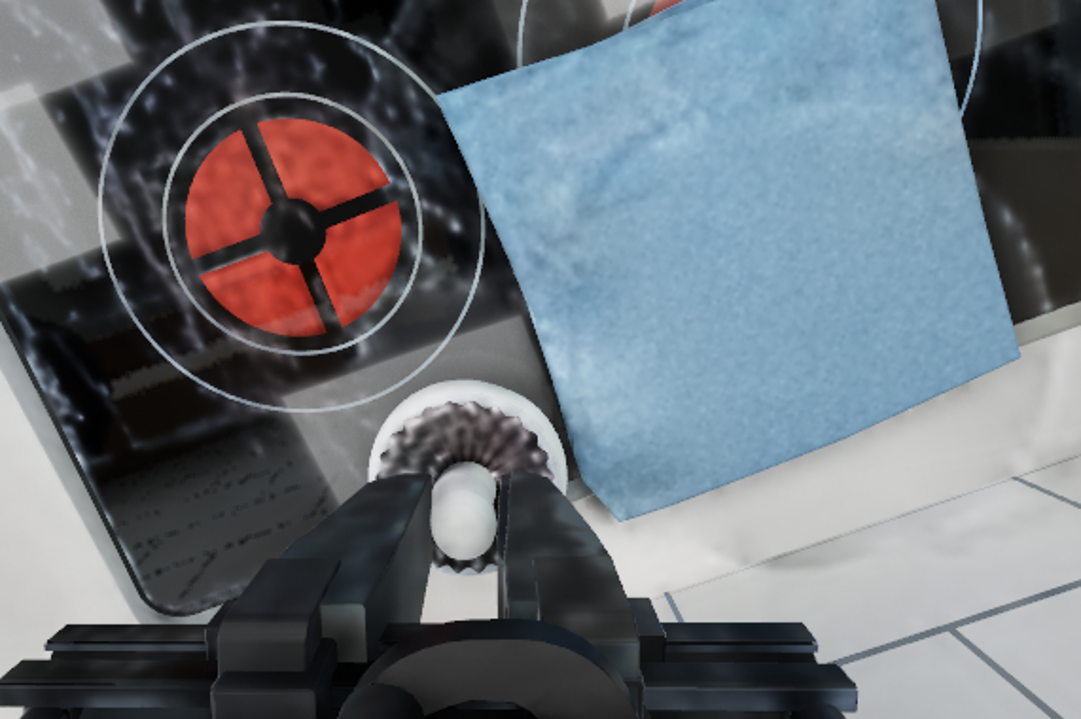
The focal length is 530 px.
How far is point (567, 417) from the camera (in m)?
0.129
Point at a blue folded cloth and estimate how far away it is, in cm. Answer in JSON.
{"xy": [816, 282], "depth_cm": 12.4}
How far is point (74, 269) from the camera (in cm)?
12.9
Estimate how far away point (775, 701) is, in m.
0.061
